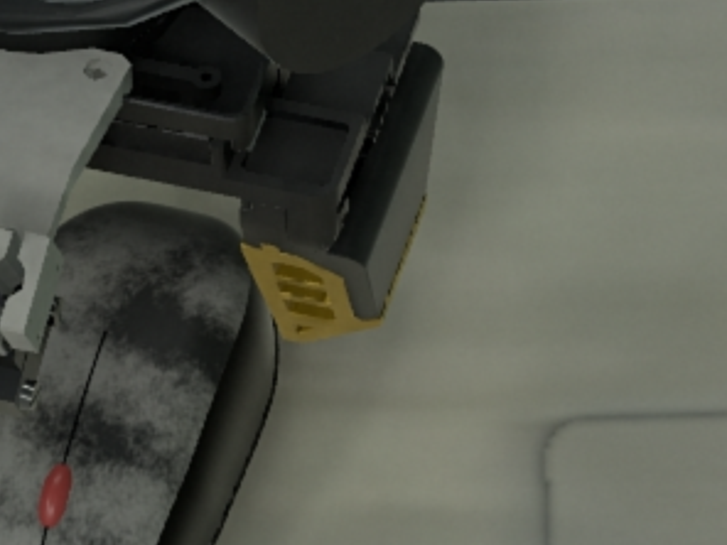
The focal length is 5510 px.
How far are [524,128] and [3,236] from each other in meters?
0.25

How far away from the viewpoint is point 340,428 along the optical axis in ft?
4.01

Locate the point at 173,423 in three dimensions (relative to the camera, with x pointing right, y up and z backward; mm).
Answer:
(-41, -33, -1188)

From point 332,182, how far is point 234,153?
0.02 metres

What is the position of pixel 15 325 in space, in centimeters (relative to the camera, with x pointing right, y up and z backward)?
(-6.5, -1.0, -103.6)

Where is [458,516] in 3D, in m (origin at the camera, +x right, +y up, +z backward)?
(0.021, -0.054, -1.207)

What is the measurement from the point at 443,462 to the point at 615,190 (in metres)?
0.08

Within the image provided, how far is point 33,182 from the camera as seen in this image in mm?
1069

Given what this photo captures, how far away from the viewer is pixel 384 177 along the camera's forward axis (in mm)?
1120

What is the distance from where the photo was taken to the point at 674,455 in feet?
3.98

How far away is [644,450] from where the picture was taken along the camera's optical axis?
1213 millimetres

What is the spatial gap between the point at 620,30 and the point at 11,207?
25.1 cm

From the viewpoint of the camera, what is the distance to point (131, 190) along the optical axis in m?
1.26

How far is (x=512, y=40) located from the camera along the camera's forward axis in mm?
1280

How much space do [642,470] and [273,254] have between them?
0.13m

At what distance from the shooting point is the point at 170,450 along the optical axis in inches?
46.69

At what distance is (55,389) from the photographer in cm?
119.3

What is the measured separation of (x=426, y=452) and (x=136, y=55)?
0.511 ft
